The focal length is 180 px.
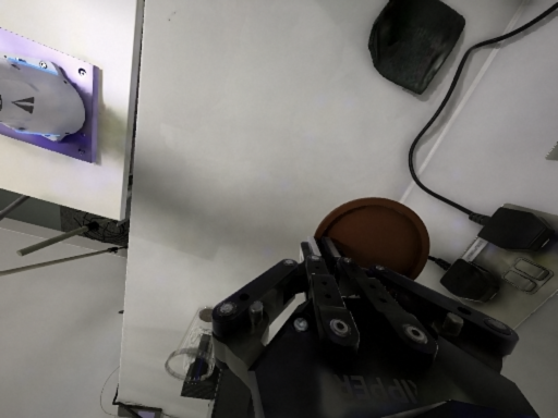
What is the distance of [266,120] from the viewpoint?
1.106 ft

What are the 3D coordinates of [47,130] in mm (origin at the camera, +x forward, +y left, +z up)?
(428, 563, 192)

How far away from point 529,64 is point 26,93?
35.13 inches

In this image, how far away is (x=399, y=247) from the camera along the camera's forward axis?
0.512 feet

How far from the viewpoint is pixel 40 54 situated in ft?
1.375

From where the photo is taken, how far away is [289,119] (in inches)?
13.30

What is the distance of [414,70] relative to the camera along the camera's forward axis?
0.996 ft

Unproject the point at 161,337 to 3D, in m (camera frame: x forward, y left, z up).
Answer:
(0.535, 0.356, -0.393)

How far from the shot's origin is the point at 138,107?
321mm

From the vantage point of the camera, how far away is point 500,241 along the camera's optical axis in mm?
218

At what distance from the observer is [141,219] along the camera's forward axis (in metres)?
0.398

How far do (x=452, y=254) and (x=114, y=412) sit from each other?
125.0cm

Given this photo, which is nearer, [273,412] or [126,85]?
[273,412]

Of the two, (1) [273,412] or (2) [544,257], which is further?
(2) [544,257]

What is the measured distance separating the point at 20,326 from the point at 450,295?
1.624 m

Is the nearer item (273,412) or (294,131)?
(273,412)

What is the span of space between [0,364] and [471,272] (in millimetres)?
1546

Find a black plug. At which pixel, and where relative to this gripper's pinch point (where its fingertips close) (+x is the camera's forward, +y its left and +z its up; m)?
(486, 285), offset (0.058, -0.225, -0.062)
